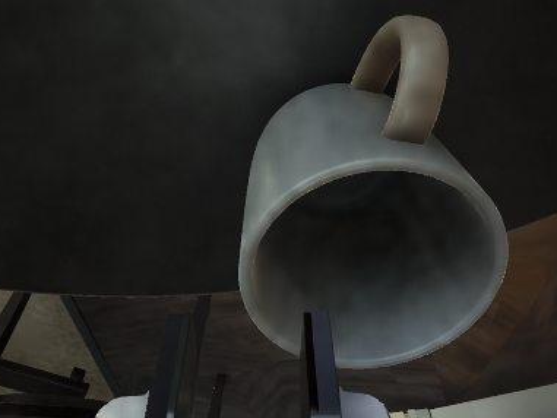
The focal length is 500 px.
1. Less than 130 mm between the lens and the gray mug near (423, 244)? (Y/N)
N
2. What is the distance between the gray mug near (423, 244) and the point at (298, 27), measured point to point, in millimeters?
113 mm
3. please estimate depth for the point at (500, 187)
Report lengths in millimeters.
276 mm
4. Guess how far the point at (282, 152) is from the lens. Report lengths in millimeters.
176 mm
5. how far between the point at (138, 225) and the point at (297, 47)
Report lengths in millimeters.
130 mm
6. Camera-to-point at (138, 225) range, in millimeters?
278 mm
